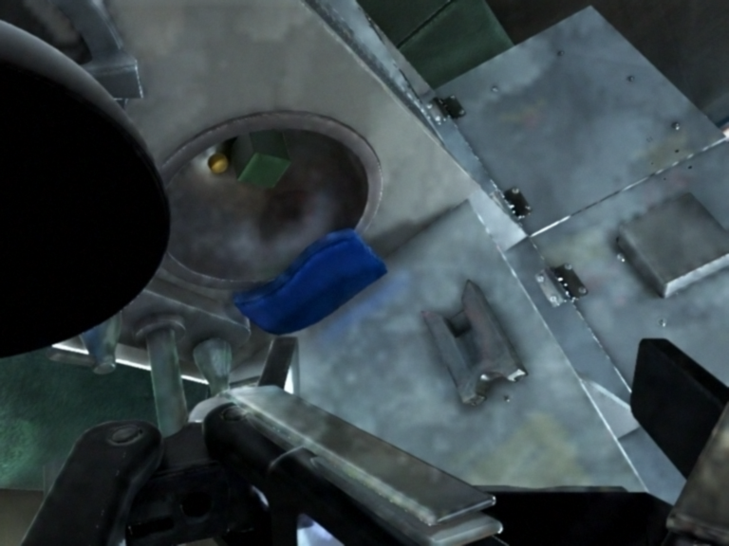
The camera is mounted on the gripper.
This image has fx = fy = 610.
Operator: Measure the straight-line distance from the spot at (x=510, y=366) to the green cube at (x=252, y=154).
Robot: about 22.0 centimeters
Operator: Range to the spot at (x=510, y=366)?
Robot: about 39.5 centimeters
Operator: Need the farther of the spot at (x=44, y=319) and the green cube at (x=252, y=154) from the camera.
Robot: the green cube at (x=252, y=154)
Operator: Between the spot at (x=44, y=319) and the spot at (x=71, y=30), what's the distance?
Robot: about 14.0 centimeters
